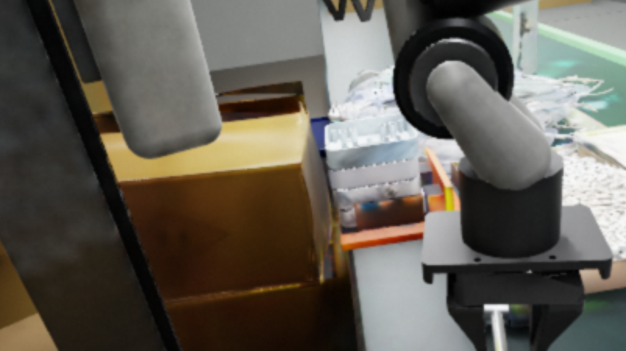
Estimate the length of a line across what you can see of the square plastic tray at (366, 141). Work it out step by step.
Actual size ≈ 11.1 cm
Endpoints: (325, 148), (416, 134)
Size in the image = √((416 − 325)² + (148 − 134)²) = 92 px
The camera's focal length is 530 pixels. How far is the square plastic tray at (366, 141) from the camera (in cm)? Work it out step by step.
Distance = focal length × actual size / size in the image = 530 × 11.1 / 92 = 63.9 cm
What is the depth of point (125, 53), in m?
0.46
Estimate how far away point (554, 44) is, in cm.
149.1
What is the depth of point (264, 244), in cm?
103.5
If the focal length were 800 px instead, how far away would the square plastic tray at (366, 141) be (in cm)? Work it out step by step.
Distance = focal length × actual size / size in the image = 800 × 11.1 / 92 = 96.5 cm
